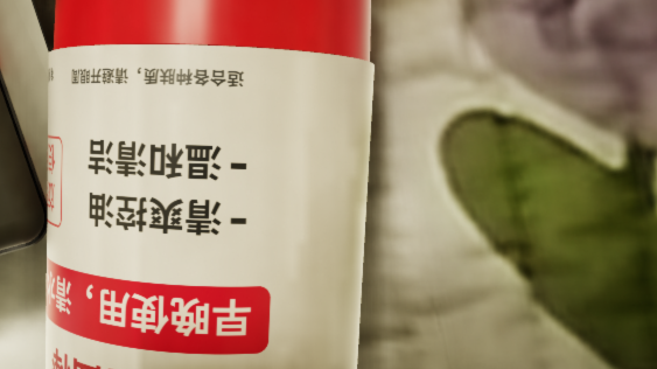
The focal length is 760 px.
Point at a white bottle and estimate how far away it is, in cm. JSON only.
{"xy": [172, 278], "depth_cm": 7.0}
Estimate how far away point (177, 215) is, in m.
0.070
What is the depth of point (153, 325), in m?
0.071
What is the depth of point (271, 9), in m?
0.069
